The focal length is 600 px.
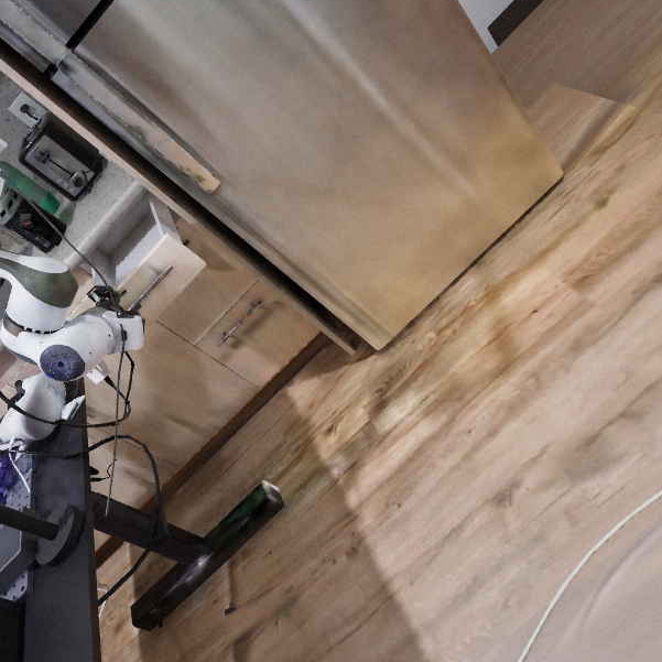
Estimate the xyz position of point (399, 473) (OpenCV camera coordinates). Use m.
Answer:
(0.180, 0.378, 1.609)

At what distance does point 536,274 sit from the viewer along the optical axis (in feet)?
5.484

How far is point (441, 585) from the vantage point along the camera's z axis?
137.4 cm

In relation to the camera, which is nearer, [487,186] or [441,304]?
[487,186]

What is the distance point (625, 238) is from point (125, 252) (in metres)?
1.312

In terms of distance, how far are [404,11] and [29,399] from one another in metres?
1.193

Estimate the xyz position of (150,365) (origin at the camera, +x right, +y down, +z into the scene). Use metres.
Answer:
(-0.553, 0.105, 1.820)

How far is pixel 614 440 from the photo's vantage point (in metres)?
1.310

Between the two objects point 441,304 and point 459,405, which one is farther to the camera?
point 441,304

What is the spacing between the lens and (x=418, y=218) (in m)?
1.675

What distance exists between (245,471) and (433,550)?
0.779 meters

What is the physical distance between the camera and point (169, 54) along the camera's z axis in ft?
4.086

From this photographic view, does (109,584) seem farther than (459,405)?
Yes

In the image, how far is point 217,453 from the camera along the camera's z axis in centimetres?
214.9

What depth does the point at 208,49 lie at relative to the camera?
1.268 meters

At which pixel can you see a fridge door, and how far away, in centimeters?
(419, 166), 159.3 centimeters

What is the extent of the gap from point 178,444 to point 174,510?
287 mm

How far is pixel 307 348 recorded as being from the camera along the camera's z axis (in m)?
2.135
